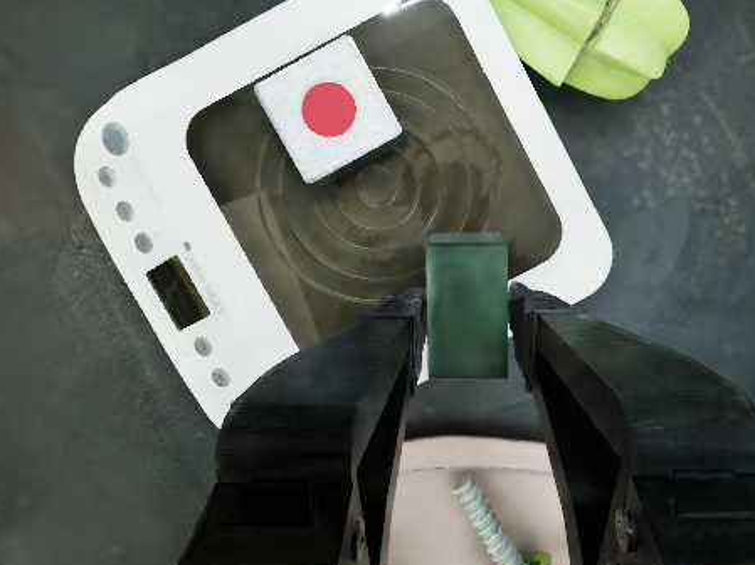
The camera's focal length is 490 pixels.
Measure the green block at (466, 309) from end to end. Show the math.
Actual span ≈ 4.4 cm
Opposite edges: (466, 232), (466, 380)
Apparent span = 380 - 232 = 148 px
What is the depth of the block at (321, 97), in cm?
16.2
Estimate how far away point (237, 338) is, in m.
0.194
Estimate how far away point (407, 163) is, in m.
0.188
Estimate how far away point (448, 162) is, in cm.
18.8
